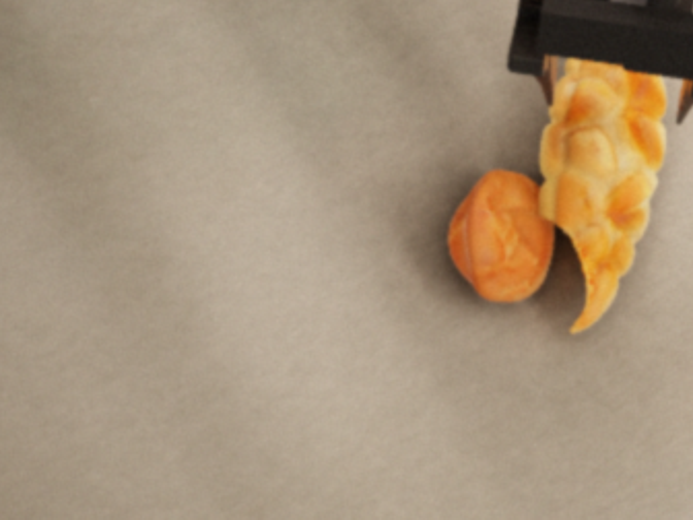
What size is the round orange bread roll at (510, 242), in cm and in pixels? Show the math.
Real span ~ 6.7 cm
Endpoints: (466, 198), (544, 276)
Span in the image = sqrt((544 - 466)**2 + (276 - 198)**2) = 110 px
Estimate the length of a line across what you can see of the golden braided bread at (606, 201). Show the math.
Real span ~ 6.8 cm
Endpoints: (540, 186), (649, 212)
Span in the image = sqrt((649 - 540)**2 + (212 - 186)**2) = 112 px
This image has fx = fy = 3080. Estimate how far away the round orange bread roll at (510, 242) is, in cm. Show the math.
Depth = focal length * real span / span in the image = 3080 * 6.7 / 110 = 187.6 cm
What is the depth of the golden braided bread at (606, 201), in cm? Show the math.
Depth = focal length * real span / span in the image = 3080 * 6.8 / 112 = 187.0 cm
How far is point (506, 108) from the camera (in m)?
1.897
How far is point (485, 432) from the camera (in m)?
1.848
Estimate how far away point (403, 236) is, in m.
1.872
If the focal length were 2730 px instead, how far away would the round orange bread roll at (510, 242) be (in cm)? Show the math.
Depth = focal length * real span / span in the image = 2730 * 6.7 / 110 = 166.3 cm
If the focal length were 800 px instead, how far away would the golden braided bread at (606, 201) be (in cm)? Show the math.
Depth = focal length * real span / span in the image = 800 * 6.8 / 112 = 48.6 cm
